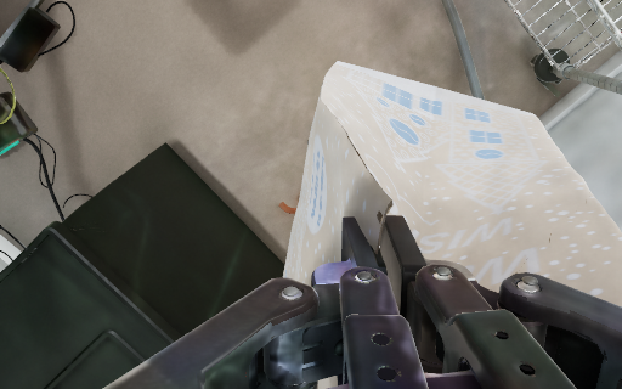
The horizontal offset in the image from the tool tip to the spot at pixel (565, 206) is 105 millimeters right.
Measured from the fingertips, the spot at pixel (411, 187) is 133 millimeters away.
Depth-wise, along the approach, the spot at pixel (565, 206) lies in front of the fingers by 72 millimeters.
Taken left-right from the claw, the spot at pixel (450, 184) is located 71 millimeters right.
For the fingertips to be even with the spot at pixel (450, 184), the arm must advance 137 millimeters.
